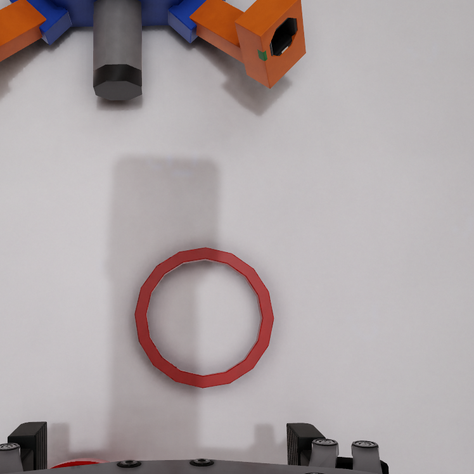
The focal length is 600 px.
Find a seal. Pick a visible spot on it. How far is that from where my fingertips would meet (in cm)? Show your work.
Where the fingertips would meet: at (167, 448), depth ~ 18.6 cm
Seal: at (142, 316), depth ~ 24.5 cm
Forward = object depth - fingertip depth = 24.5 - 18.6 = 5.9 cm
Right of the fingertips ~ -1.0 cm
Down from the fingertips ~ -3.2 cm
Distance = sqrt(forward**2 + right**2 + down**2) = sqrt(5.9**2 + (-1.0)**2 + (-3.2)**2) = 6.8 cm
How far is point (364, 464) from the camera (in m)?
0.140
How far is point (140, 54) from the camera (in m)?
0.249
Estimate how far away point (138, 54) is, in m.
0.248
